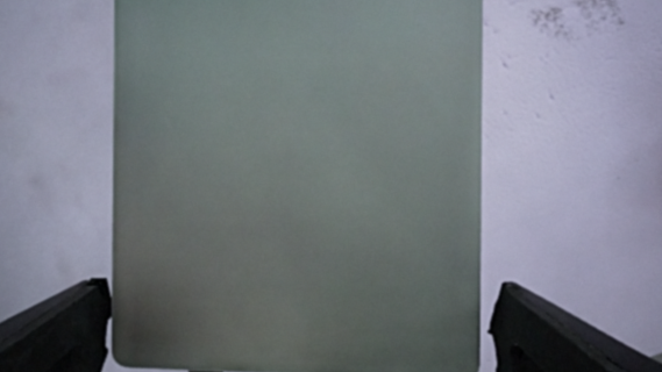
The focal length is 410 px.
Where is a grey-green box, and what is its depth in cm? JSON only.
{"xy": [270, 185], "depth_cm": 8.8}
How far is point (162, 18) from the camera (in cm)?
8.7
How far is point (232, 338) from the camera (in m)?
0.089
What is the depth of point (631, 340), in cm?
24.9
